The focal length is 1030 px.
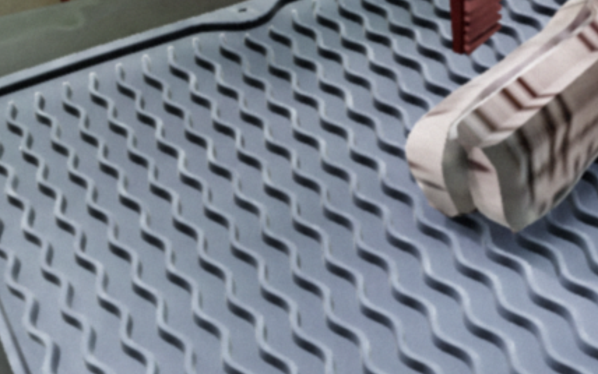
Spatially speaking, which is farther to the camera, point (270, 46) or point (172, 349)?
point (270, 46)

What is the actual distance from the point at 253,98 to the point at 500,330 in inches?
6.51

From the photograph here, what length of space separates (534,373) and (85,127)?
21.6 cm

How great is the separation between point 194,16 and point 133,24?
1.16 inches

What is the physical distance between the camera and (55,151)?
419 mm

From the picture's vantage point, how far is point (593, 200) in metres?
0.36

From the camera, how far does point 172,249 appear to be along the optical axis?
14.10 inches

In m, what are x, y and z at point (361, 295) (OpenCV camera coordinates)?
(0.020, 0.035, 0.329)

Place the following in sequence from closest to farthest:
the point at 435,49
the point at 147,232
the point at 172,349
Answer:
the point at 172,349 → the point at 147,232 → the point at 435,49

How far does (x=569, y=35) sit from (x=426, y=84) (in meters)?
0.07

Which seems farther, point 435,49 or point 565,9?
point 435,49

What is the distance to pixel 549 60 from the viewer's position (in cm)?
35.5

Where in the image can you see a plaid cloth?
(594,52)

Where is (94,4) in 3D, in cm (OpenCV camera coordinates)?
(-10.1, -9.0, 51.8)

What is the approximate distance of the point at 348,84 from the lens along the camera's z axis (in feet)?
1.42

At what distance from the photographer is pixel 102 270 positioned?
0.35 meters

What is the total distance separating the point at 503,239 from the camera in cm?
34.9

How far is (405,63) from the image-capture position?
0.44 metres
